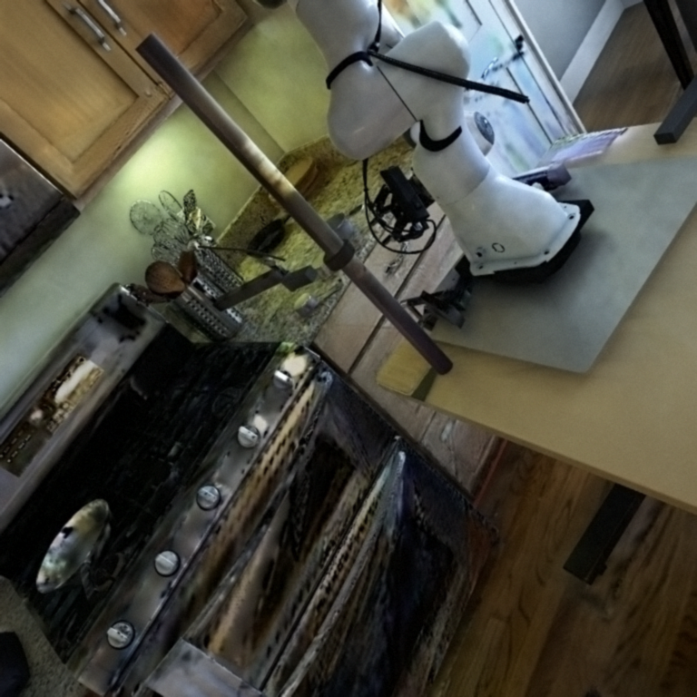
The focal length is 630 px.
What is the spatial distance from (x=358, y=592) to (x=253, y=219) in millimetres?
1216

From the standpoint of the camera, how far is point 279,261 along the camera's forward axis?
183.0cm

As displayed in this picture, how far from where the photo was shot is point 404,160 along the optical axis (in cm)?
171.6

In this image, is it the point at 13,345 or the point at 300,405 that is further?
the point at 13,345

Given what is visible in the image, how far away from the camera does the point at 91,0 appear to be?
1.47 m

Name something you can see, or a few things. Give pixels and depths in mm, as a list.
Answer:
- black stove (270, 349): 1439 mm
- pan (78, 538): 1391 mm
- brown wooden spoon (164, 272): 1657 mm
- small silver measuring cup (300, 305): 1475 mm

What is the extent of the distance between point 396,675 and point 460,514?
43.0cm

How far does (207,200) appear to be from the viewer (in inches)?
78.98

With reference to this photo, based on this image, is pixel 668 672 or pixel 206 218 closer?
pixel 668 672

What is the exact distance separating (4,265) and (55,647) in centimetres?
76.4

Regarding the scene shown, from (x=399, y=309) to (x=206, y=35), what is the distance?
3.533ft

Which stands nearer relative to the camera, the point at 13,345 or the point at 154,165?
the point at 13,345

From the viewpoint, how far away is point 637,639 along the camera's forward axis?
144.6cm

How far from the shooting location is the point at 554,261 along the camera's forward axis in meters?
1.05

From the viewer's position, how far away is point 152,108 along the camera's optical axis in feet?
5.12

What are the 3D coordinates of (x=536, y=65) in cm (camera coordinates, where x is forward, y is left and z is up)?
(201.8, -60.4, 90.7)

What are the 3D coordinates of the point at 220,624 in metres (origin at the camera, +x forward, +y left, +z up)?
(1.252, 0.254, -0.550)

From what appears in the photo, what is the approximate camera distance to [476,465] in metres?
1.85
